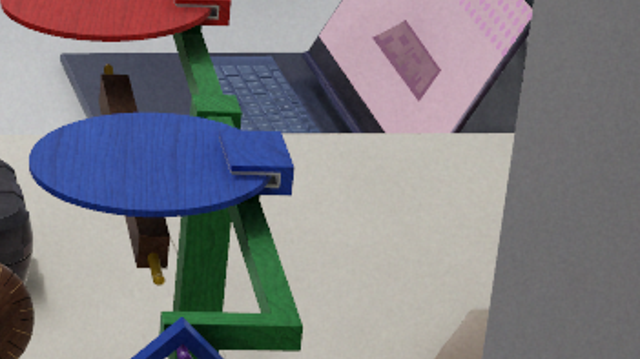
What's the as-the-crow-flies distance from the spot at pixel column 588, row 164 to the stand at column 208, row 263?
About 0.75 metres.

Taking depth into account, what's the distance between the blue oval disc at column 183, row 153 and the red oval disc at column 37, row 6?
About 0.24 metres.

Which of the blue oval disc at column 183, row 153 and the spot at pixel column 588, row 164 is at the front, depth-wise?
The spot at pixel column 588, row 164.

Give me the range from the camera to the stand at column 208, row 263.
About 1.72 metres.

Determine whether the red oval disc at column 37, row 6 is located at a distance greater than 0.9 metres from the camera. True or false?
True.

What's the camera depth reading for the spot at pixel column 30, row 132?
About 2.77 metres.

